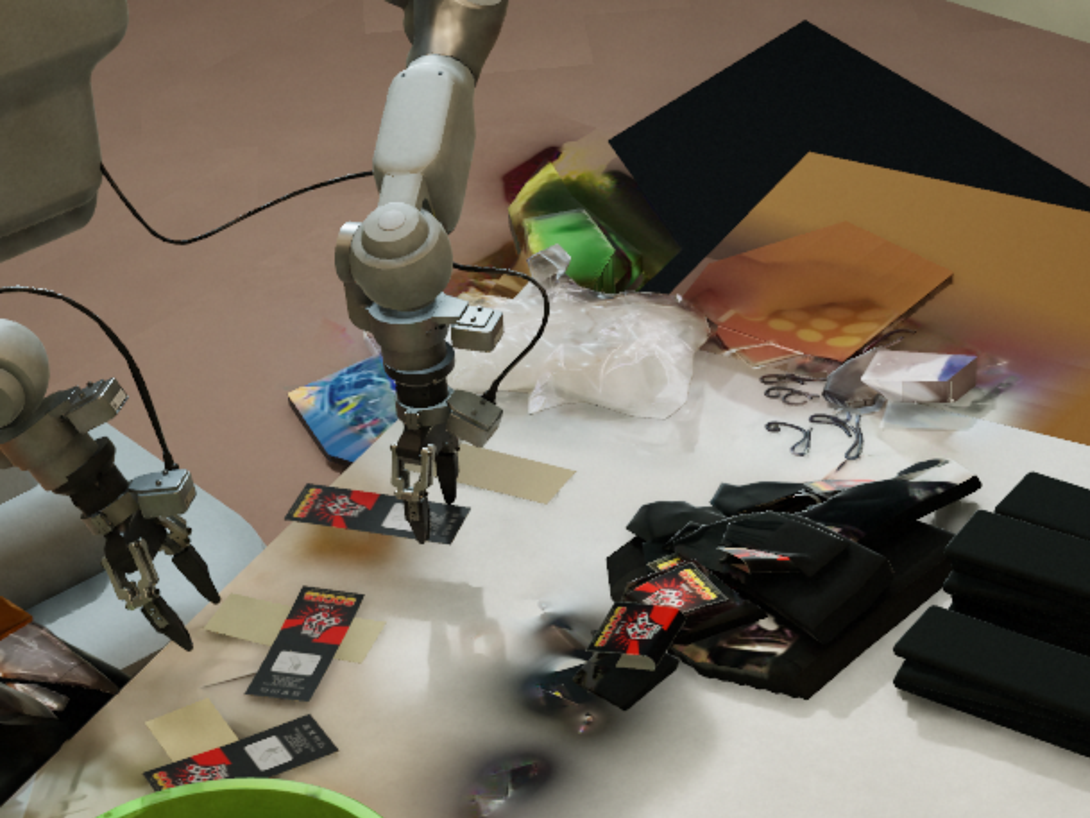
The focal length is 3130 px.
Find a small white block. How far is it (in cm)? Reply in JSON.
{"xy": [915, 371], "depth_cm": 332.7}
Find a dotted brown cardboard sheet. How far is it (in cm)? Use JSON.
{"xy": [818, 303], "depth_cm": 351.6}
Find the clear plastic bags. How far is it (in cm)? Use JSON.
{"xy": [613, 346], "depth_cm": 336.4}
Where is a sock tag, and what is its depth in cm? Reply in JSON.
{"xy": [333, 502], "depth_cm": 313.3}
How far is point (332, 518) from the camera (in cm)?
311.0
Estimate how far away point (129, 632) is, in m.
3.469
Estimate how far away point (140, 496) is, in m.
2.780
